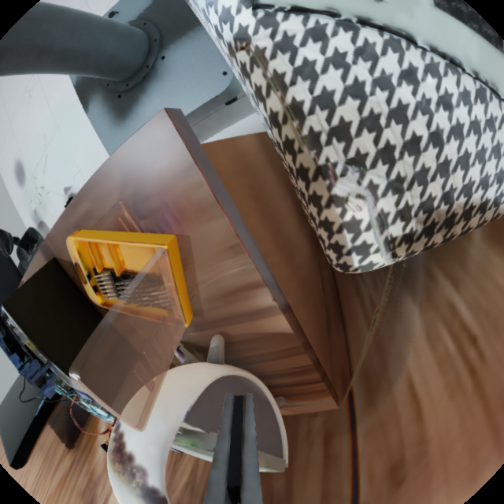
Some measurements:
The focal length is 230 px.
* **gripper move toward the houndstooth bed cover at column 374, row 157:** right 14.5 centimetres, up 16.4 centimetres, forward 15.2 centimetres
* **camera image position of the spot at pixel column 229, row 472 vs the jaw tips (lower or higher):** lower
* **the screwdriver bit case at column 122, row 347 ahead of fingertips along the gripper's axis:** 0.9 centimetres
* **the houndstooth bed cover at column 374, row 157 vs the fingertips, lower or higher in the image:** higher
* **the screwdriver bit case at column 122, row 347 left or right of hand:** left
